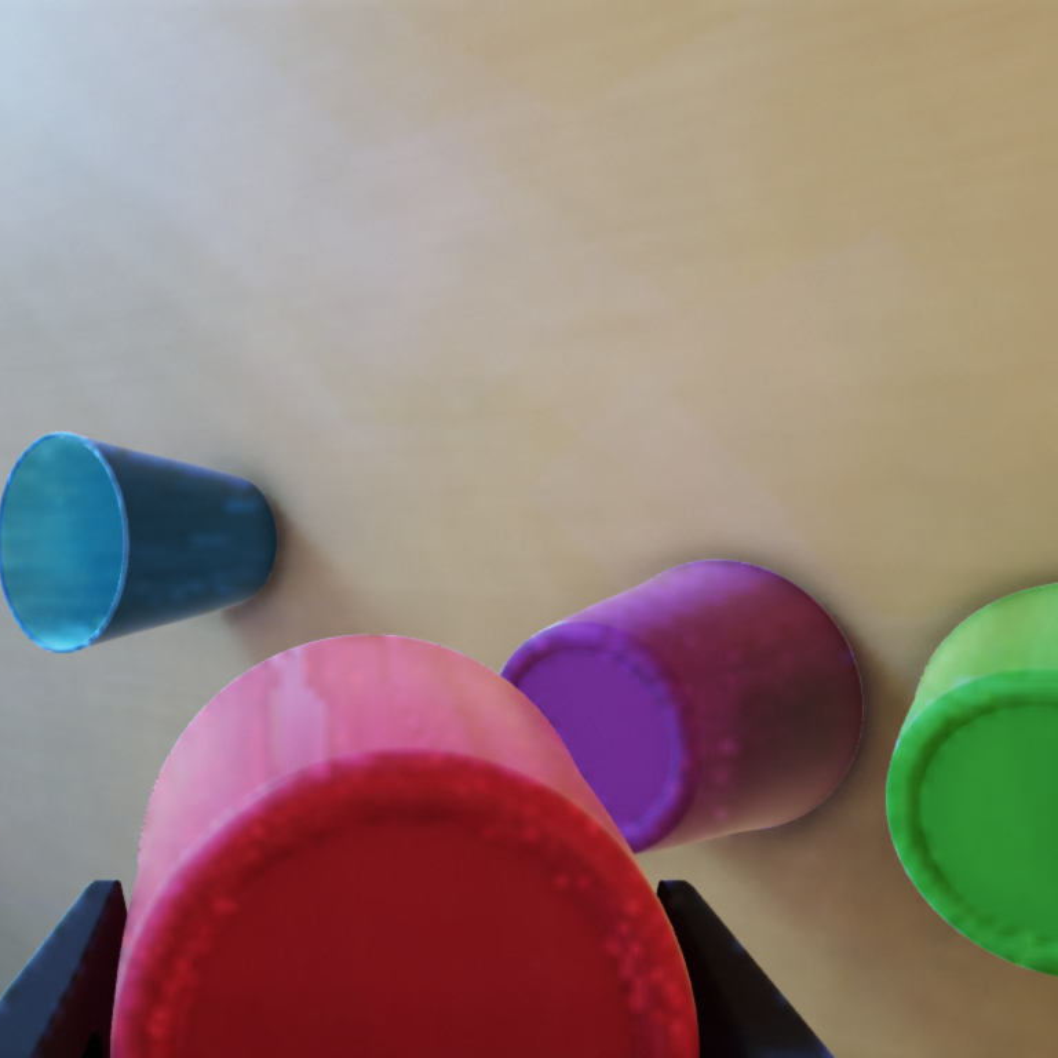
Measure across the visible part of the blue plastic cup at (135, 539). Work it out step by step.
Real size: about 6.7 cm
Edge pixels: (109, 640), (157, 456)
Size in the image = sqrt((157 - 109)^2 + (640 - 456)^2) = 190 px
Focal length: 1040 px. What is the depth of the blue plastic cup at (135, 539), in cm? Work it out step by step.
Distance = focal length * real size / size in the image = 1040 * 6.7 / 190 = 36.7 cm
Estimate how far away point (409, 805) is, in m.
0.093
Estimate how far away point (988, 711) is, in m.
0.183
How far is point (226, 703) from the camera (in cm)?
16.0
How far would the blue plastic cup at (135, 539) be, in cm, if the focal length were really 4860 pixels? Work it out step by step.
Distance = focal length * real size / size in the image = 4860 * 6.7 / 190 = 171.4 cm
